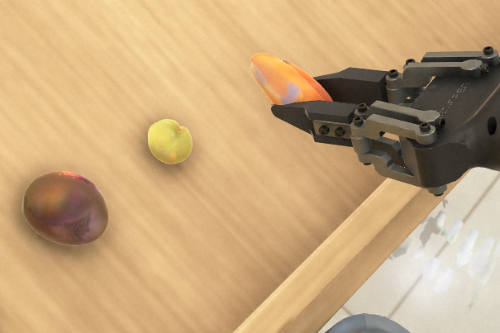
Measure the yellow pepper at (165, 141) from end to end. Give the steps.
True size ≈ 2.7 cm
Edges: (147, 141), (192, 141)
Size in the image = 192 - 147 = 45 px
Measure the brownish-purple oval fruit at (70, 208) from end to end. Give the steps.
True size ≈ 4.7 cm
Edges: (22, 208), (107, 208)
Size in the image = 107 - 22 = 85 px
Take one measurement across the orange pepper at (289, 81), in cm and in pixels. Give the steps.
True size ≈ 2.6 cm
Edges: (273, 103), (300, 68)
Size in the image = sqrt((300 - 273)^2 + (103 - 68)^2) = 44 px
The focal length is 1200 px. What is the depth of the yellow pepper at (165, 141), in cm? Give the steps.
Depth = focal length * true size / size in the image = 1200 * 2.7 / 45 = 72.0 cm
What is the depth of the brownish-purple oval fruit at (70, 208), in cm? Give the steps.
Depth = focal length * true size / size in the image = 1200 * 4.7 / 85 = 66.4 cm
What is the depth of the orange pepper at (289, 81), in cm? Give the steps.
Depth = focal length * true size / size in the image = 1200 * 2.6 / 44 = 70.9 cm
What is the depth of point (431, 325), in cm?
170.9
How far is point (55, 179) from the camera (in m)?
0.657
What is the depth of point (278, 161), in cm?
74.4
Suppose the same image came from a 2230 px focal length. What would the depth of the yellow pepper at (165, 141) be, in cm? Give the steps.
Depth = focal length * true size / size in the image = 2230 * 2.7 / 45 = 133.8 cm
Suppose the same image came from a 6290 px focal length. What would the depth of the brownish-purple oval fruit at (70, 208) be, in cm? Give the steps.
Depth = focal length * true size / size in the image = 6290 * 4.7 / 85 = 347.8 cm
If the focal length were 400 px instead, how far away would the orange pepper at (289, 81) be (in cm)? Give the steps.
Depth = focal length * true size / size in the image = 400 * 2.6 / 44 = 23.6 cm
